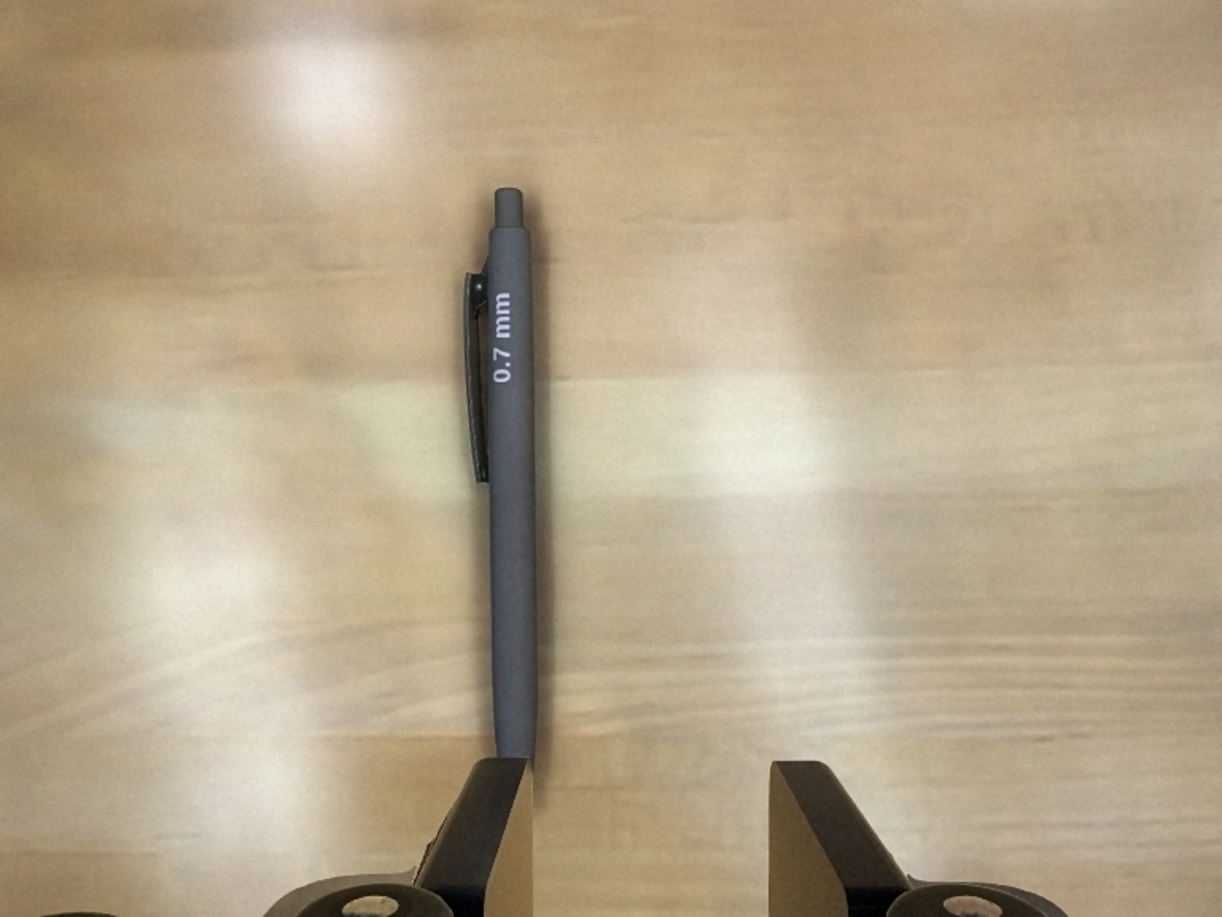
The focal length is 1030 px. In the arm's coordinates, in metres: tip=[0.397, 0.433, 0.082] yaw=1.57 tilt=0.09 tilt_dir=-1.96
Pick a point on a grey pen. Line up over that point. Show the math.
Grey pen: pixel (517, 449)
Where the gripper would land: (673, 673)
Offset right in the picture ≈ -0.033 m
Offset up in the picture ≈ 0.049 m
Picture right, in the arm's axes = (cos(yaw), sin(yaw)) = (cos(1.57), sin(1.57)) = (0.001, 1.000)
Picture up, in the arm's axes = (-sin(yaw), cos(yaw)) = (-1.000, 0.001)
Move = offset right · picture right + offset up · picture up = -0.033 · (0.001, 1.000) + 0.049 · (-1.000, 0.001) = (-0.049, -0.033) m
Target = tip + move = (0.397, 0.433) + (-0.049, -0.033) = (0.348, 0.400) m
Length of the move = √((-0.049)² + (-0.033)²) = 0.059 m
Lined up before moving (within 0.02 m)? 0.059 ≥ 0.02, so no
